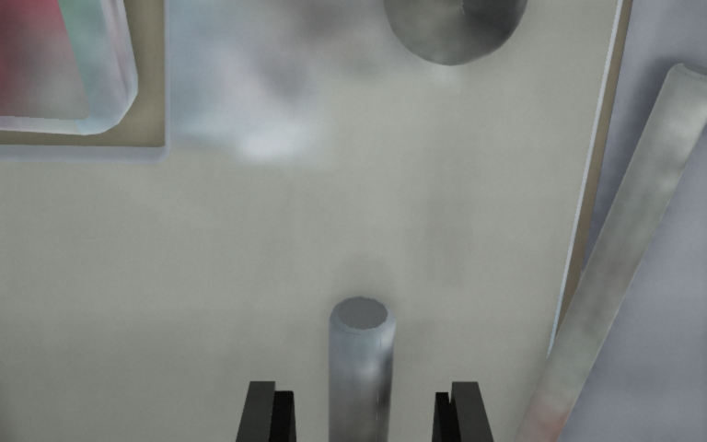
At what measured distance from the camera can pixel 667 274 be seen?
0.466ft

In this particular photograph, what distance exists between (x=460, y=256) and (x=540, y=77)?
35mm

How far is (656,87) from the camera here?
122 mm

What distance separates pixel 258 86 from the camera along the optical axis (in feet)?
0.384

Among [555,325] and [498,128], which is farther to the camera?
[555,325]

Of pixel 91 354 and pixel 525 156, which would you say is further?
pixel 91 354

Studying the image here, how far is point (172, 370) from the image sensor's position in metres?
0.148

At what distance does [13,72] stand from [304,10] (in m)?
0.042

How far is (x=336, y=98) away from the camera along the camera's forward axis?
118 millimetres

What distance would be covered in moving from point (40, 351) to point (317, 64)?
0.079m

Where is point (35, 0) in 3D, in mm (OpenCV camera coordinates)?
(-42, -29, 99)

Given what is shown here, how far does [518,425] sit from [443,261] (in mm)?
43

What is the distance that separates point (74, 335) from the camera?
0.470 feet

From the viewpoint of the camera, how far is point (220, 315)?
141mm

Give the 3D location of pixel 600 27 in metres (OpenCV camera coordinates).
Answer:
(0.037, -0.029, 0.113)

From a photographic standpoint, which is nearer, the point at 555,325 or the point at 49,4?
the point at 49,4

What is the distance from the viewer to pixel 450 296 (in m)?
0.139
